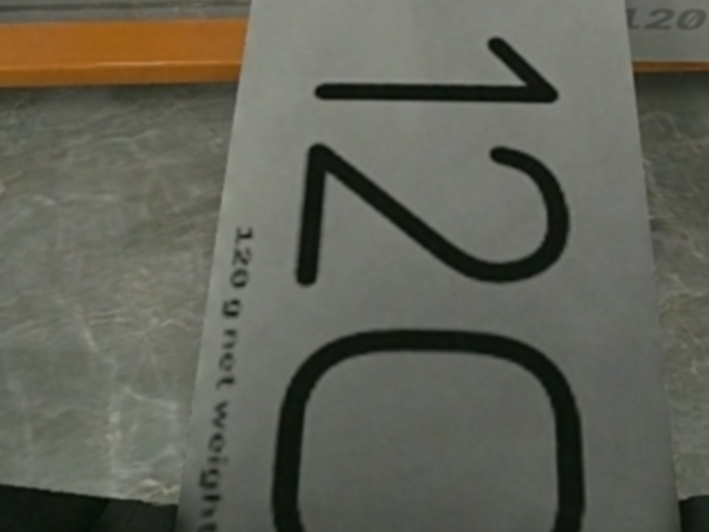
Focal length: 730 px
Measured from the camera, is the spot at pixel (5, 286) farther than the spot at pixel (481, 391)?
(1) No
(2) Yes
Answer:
(2)
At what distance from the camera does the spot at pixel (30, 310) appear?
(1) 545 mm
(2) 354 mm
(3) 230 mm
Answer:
(3)
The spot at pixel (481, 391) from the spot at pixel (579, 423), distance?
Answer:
10 mm.
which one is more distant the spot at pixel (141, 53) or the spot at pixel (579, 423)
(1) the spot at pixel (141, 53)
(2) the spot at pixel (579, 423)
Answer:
(1)
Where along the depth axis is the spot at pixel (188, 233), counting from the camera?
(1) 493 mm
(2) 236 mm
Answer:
(2)
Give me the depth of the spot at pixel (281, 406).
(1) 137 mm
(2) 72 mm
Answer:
(2)
